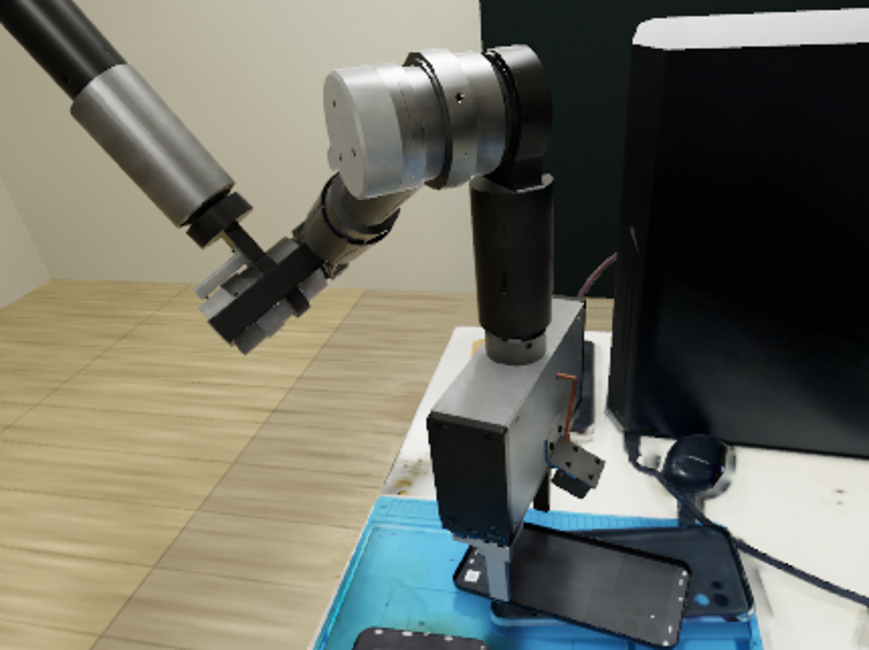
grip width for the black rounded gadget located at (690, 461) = 2 in
